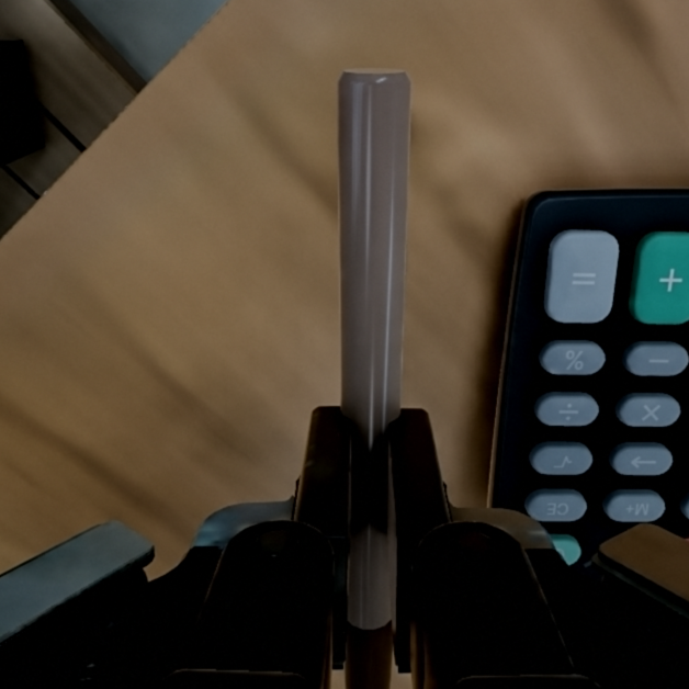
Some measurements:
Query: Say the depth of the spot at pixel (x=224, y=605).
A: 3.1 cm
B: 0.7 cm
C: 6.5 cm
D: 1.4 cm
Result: C
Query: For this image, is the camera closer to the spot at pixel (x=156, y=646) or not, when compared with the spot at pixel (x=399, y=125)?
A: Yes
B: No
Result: A
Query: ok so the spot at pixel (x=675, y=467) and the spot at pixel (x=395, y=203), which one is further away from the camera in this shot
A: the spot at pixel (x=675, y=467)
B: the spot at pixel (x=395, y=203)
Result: A
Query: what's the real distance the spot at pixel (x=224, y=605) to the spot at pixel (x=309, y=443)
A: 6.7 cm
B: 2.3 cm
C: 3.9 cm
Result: C
